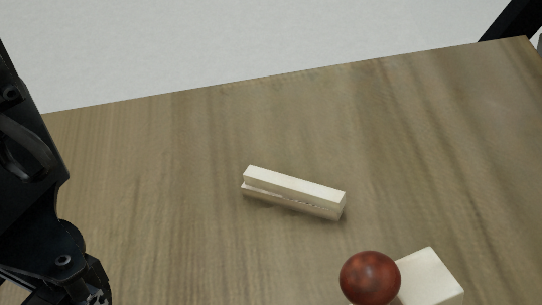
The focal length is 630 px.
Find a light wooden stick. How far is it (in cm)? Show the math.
Location: (250, 193)
Endpoints: (240, 188), (340, 216)
Size in pixels = sqrt((340 - 240)^2 + (216 - 188)^2) = 104 px
True size ≈ 7.1 cm
Distance from the camera = focal length * true size / size in pixels = 630 * 7.1 / 104 = 43.0 cm
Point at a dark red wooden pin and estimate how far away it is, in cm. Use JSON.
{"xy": [374, 276], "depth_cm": 27.0}
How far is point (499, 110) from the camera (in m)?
0.458
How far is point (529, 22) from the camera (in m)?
0.513
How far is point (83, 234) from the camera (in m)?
0.420
